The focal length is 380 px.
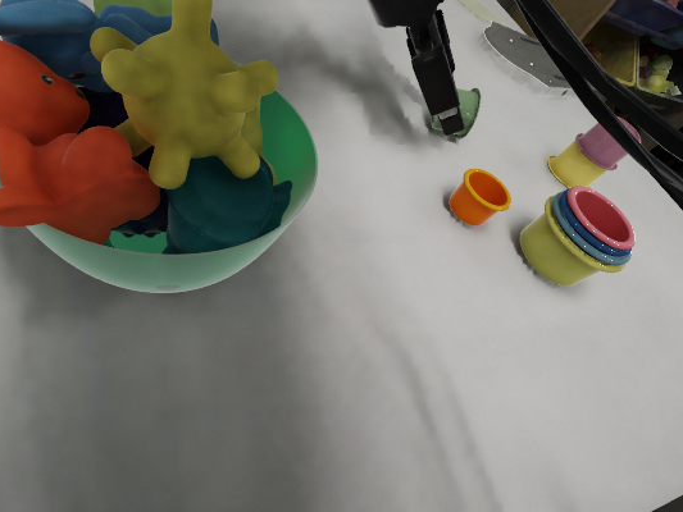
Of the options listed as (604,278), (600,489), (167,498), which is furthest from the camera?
(604,278)

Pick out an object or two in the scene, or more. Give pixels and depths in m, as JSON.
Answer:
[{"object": "orange cup", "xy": [487, 199], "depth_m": 0.375}, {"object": "multicolour stacked cups", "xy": [541, 248], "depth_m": 0.351}, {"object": "yellow spiky toy", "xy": [204, 110], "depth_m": 0.135}, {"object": "red stacking cup", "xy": [613, 223], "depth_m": 0.357}, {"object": "red orange toy", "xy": [96, 164], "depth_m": 0.121}]

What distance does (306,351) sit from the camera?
232 mm

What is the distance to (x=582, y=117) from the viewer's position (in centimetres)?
64.7

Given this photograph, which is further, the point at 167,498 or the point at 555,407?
the point at 555,407

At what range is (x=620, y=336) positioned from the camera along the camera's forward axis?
0.359 metres

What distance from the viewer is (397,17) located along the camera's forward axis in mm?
321

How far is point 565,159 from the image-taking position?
1.562 ft

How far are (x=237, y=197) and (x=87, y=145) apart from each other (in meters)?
0.058

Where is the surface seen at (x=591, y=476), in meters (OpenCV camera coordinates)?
(0.168, 0.150, 0.262)

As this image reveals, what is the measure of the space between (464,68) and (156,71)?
22.07 inches

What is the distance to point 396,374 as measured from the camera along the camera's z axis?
247mm

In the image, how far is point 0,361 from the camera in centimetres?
17.0

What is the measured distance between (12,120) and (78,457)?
0.468 ft

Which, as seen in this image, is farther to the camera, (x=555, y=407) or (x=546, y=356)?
(x=546, y=356)

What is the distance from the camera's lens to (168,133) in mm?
137

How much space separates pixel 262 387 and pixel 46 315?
0.118 metres

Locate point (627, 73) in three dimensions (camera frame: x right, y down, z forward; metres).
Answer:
(0.960, -0.615, 1.314)
